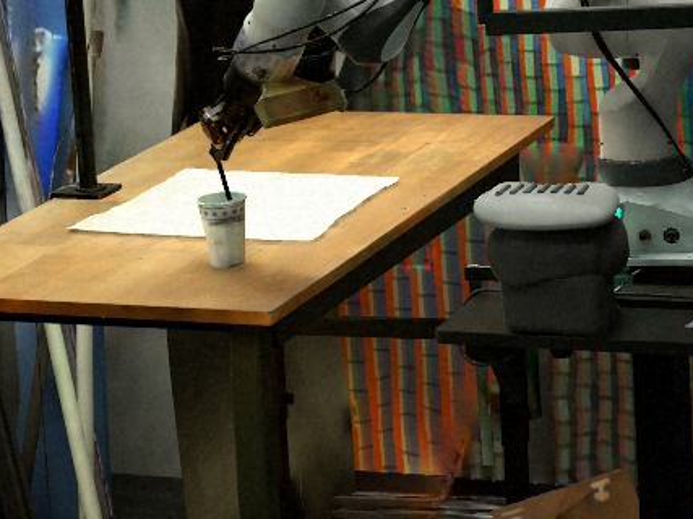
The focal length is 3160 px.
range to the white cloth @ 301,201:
15.5 ft.
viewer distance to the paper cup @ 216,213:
14.2 ft.
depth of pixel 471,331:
14.1 ft.
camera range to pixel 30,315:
14.2 ft.
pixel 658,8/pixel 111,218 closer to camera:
Pixel 658,8.
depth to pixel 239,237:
14.3 ft.
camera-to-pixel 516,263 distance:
13.8 ft.
